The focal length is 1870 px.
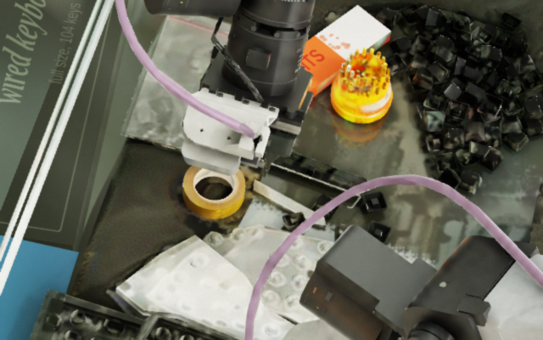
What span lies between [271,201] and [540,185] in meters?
0.227

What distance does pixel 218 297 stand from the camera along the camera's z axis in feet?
4.849

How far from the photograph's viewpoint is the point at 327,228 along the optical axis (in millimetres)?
1533

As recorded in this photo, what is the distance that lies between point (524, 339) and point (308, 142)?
1.690 feet

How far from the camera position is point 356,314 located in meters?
1.210

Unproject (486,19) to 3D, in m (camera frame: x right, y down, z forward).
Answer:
(0.191, -0.133, 1.666)

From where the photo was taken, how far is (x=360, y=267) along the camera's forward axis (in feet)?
3.933

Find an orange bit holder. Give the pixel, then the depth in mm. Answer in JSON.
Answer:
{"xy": [367, 75], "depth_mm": 1584}

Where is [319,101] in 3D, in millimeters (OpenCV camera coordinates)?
(41, -59, 1604)

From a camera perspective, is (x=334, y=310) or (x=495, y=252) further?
(x=334, y=310)

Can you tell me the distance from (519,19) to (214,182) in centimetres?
32.2

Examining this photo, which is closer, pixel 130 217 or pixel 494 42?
pixel 130 217

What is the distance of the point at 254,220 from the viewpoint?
1532 mm

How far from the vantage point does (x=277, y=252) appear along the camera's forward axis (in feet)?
4.211

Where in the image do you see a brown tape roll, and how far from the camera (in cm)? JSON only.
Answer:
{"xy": [237, 180], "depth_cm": 153.5}

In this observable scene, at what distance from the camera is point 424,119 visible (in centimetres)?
158.6

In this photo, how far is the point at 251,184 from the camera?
155.1cm

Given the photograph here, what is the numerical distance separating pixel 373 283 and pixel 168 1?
268 mm

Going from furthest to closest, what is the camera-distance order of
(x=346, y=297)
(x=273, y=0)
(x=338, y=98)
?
(x=338, y=98), (x=273, y=0), (x=346, y=297)
